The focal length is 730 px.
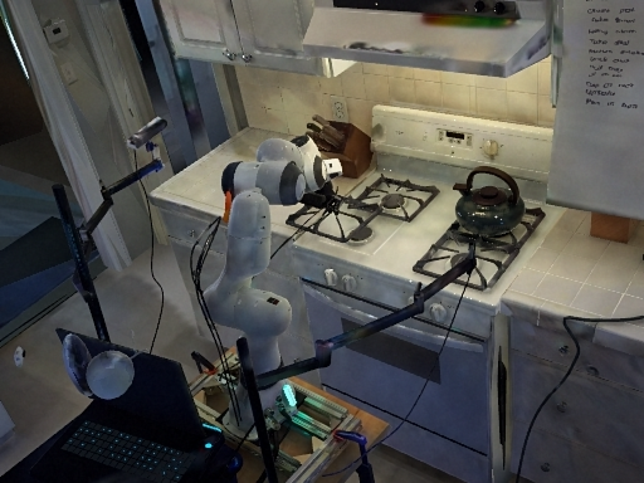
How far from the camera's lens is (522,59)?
1.875 m

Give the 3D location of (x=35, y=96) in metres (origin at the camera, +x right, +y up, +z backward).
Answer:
(-1.429, 0.726, -3.625)

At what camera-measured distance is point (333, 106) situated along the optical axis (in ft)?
9.585

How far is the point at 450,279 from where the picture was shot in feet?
5.626

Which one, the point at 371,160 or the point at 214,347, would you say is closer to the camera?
the point at 371,160

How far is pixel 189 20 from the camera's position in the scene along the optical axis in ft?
8.869

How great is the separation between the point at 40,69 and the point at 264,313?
7.562 ft

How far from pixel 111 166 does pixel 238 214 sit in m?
2.423

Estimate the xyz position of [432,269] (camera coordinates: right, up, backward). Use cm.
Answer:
(34.7, -8.9, -228.6)

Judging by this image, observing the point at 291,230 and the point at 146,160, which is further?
the point at 146,160

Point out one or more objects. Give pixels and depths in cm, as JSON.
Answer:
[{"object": "green kettle", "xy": [494, 222], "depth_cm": 225.3}, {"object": "burner grate", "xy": [350, 200], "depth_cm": 255.2}]

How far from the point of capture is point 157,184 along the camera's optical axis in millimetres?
4137

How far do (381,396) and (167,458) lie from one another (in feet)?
3.598

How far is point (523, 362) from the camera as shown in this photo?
220.0 cm

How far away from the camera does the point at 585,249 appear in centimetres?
219.3

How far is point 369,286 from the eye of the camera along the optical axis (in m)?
2.336

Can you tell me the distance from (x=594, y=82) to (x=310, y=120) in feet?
4.635

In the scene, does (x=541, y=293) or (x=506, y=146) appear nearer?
(x=541, y=293)
